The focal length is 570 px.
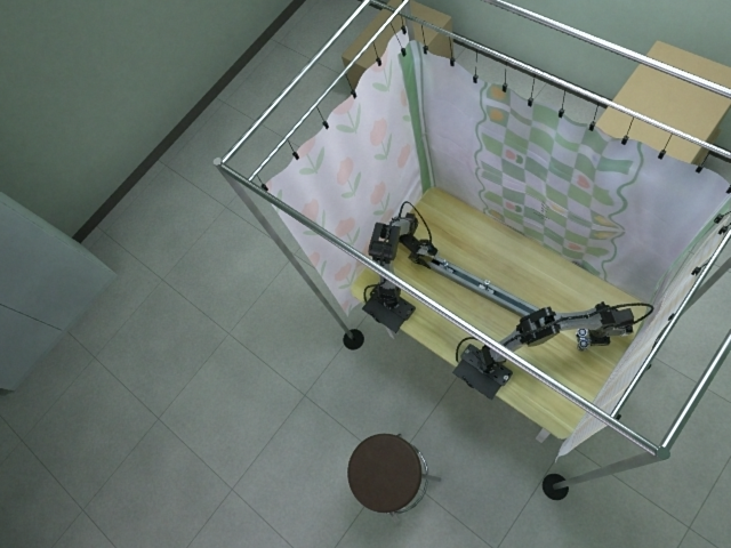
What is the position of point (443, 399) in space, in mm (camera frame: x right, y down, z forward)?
(402, 642, 2919)

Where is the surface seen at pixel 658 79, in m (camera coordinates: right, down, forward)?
(1.303, -0.866, 2.528)

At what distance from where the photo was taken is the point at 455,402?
290.1 centimetres

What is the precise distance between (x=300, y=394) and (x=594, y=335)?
63.92 inches

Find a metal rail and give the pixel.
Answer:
(468, 283)

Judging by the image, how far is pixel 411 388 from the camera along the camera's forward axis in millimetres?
2970

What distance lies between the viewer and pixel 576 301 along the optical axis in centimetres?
223.5

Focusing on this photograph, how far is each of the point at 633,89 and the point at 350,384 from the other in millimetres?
1969

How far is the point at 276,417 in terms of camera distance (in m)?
3.048

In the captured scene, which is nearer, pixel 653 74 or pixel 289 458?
pixel 653 74

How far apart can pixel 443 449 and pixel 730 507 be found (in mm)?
1271

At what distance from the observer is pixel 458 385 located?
2.931 metres

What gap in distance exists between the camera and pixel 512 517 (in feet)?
8.709

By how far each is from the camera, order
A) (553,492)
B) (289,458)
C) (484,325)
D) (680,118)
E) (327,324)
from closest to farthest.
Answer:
(484,325), (680,118), (553,492), (289,458), (327,324)

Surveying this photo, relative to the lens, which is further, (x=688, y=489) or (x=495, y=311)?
(x=688, y=489)

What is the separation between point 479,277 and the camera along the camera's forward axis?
90.72 inches

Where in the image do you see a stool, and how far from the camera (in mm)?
[392,462], 2403 mm

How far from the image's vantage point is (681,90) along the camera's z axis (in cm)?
248.5

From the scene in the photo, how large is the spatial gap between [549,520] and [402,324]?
1195mm
